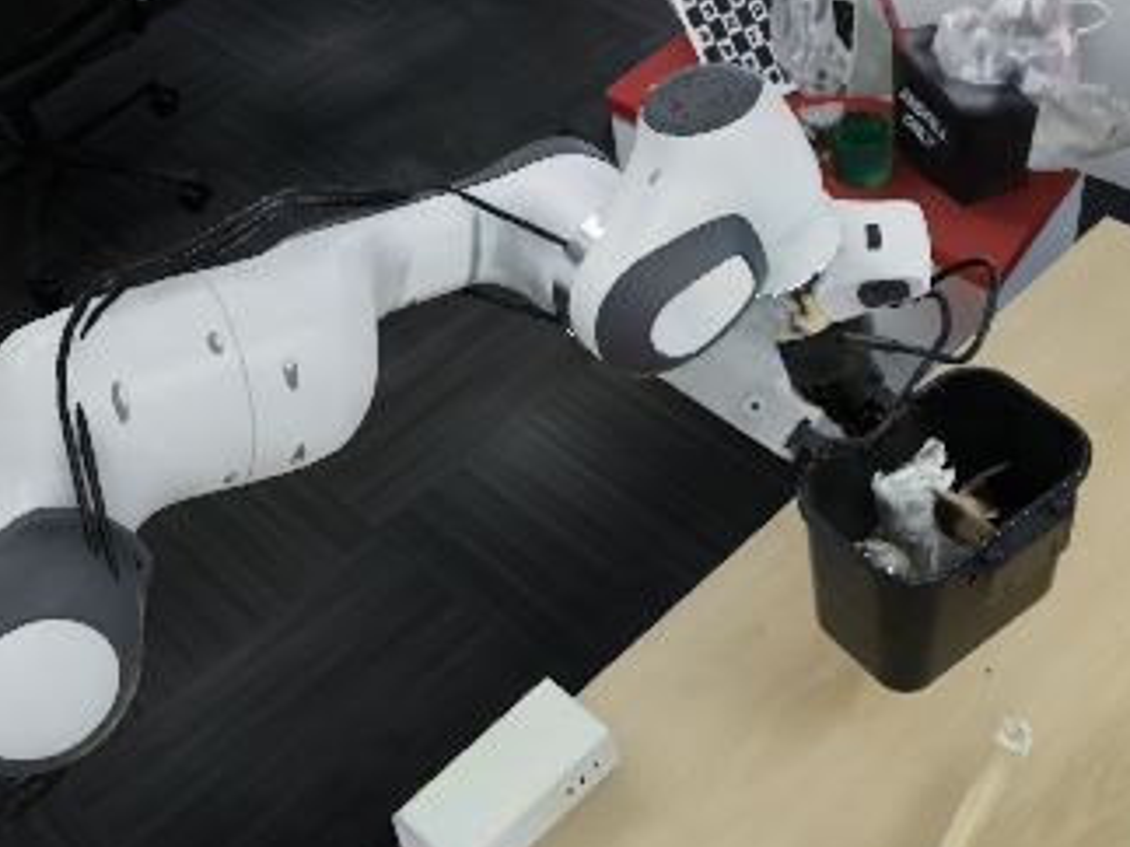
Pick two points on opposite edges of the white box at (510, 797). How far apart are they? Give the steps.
Physical span: about 8.9 cm
Endpoints: (467, 749), (542, 832)
Span in pixels = sqrt((542 - 467)^2 + (832 - 749)^2) = 112 px
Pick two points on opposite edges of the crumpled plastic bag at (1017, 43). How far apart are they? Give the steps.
Physical span: about 15.5 cm
Endpoints: (951, 76), (1073, 17)
Span in pixels = sqrt((1073 - 951)^2 + (76 - 17)^2) = 136 px
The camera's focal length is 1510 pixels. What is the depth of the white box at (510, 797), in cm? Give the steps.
Depth = focal length * physical span / span in pixels = 1510 * 8.9 / 112 = 120.0 cm
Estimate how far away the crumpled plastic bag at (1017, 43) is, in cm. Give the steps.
Depth = focal length * physical span / span in pixels = 1510 * 15.5 / 136 = 172.1 cm
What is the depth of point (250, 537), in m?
2.50
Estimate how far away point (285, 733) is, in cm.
223.4
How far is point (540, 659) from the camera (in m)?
2.25
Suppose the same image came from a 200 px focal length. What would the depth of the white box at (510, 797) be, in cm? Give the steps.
Depth = focal length * physical span / span in pixels = 200 * 8.9 / 112 = 15.9 cm
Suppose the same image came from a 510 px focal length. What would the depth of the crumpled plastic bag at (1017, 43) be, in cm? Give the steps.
Depth = focal length * physical span / span in pixels = 510 * 15.5 / 136 = 58.1 cm
